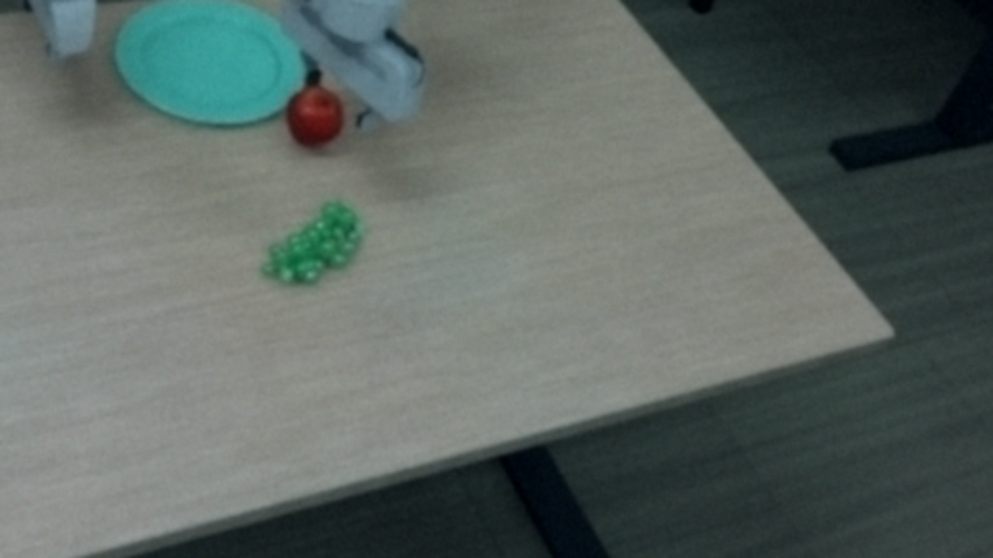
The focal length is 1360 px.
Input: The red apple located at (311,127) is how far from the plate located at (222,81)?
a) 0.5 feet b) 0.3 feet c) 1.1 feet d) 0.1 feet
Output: a
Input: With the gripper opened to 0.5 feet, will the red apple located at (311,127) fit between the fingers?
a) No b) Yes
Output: b
